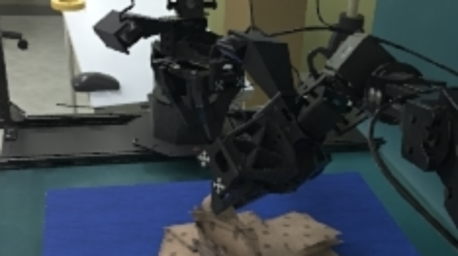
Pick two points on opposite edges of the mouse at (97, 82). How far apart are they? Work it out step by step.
Real span ≈ 10.1 cm
Opposite edges: (72, 82), (119, 82)
Span in pixels = 119 - 72 = 47 px
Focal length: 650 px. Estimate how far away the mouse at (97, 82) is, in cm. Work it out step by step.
Distance = focal length * real span / span in pixels = 650 * 10.1 / 47 = 139.7 cm
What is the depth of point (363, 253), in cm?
84.6
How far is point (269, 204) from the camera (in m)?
0.930
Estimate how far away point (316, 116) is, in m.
0.597
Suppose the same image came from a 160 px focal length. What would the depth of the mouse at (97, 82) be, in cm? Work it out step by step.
Distance = focal length * real span / span in pixels = 160 * 10.1 / 47 = 34.4 cm
